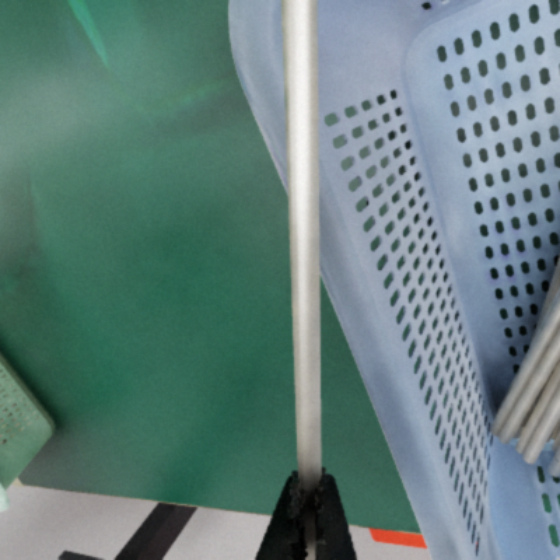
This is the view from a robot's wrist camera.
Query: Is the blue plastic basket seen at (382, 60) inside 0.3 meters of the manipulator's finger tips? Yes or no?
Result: yes
